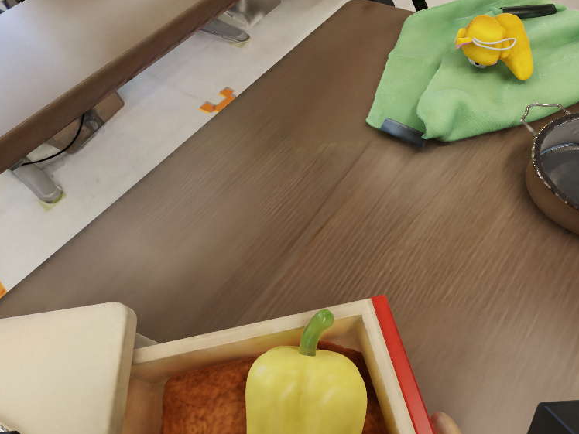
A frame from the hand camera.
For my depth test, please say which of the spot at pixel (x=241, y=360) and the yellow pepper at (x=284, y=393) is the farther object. The spot at pixel (x=241, y=360)
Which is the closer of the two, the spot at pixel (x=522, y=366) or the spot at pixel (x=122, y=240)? The spot at pixel (x=522, y=366)
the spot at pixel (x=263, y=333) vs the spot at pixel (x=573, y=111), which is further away The spot at pixel (x=573, y=111)
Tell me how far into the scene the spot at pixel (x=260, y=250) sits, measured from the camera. 270 mm
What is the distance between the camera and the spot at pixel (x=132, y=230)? 298 mm
